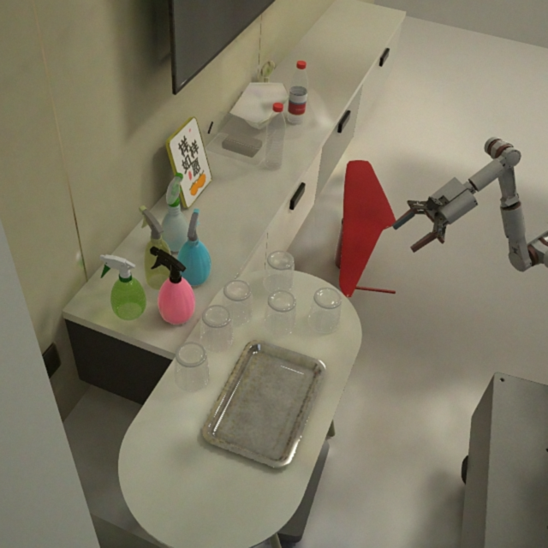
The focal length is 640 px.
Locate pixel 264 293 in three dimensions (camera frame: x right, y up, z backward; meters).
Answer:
(-0.026, -0.051, -1.698)

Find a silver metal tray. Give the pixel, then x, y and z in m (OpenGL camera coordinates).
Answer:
(258, 418), at (-0.035, -0.322, -1.425)

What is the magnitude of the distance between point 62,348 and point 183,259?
0.402 m

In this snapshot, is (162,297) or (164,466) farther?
(162,297)

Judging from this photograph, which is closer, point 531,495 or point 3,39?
point 3,39

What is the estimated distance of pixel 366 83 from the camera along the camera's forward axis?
272.8cm

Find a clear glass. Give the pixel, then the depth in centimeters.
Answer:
(279, 308), 153.9 centimeters

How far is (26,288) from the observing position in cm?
145.3

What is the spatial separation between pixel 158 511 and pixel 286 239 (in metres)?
1.166

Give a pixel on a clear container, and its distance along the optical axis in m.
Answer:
[243,147], 2.086 m

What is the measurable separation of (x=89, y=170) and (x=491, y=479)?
3.802ft

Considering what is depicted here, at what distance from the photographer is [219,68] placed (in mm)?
2086

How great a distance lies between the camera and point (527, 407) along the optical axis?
4.972ft

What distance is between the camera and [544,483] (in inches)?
54.26

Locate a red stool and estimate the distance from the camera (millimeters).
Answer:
[374,206], 2304 millimeters

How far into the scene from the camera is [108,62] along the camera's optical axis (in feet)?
4.838

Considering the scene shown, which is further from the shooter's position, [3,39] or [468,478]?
[468,478]

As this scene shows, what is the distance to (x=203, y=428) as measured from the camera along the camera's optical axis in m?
1.381

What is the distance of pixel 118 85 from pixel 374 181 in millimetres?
1159

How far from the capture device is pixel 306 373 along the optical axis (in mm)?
1521

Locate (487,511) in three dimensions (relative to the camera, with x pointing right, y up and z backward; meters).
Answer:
(0.442, -0.492, -1.324)
